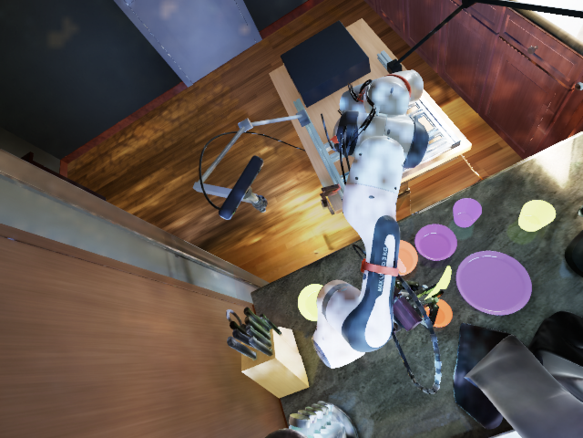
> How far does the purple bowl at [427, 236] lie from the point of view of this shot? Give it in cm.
101.1 cm
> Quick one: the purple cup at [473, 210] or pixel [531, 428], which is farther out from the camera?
the purple cup at [473, 210]
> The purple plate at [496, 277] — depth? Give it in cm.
89.5 cm
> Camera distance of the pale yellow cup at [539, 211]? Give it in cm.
89.3 cm
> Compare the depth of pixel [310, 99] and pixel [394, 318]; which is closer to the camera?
pixel [394, 318]
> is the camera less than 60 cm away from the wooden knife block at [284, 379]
no
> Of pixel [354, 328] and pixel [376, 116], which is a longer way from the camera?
pixel [376, 116]
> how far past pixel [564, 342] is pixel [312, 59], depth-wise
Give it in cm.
79.2 cm
